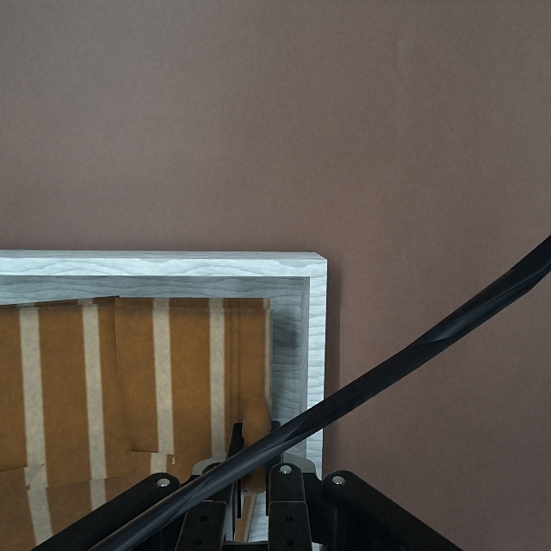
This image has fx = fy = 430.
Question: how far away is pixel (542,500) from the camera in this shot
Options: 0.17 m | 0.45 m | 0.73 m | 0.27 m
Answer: 0.27 m

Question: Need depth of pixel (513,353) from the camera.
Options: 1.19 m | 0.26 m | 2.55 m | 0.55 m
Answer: 0.26 m

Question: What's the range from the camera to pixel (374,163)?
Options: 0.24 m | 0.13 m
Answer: 0.24 m

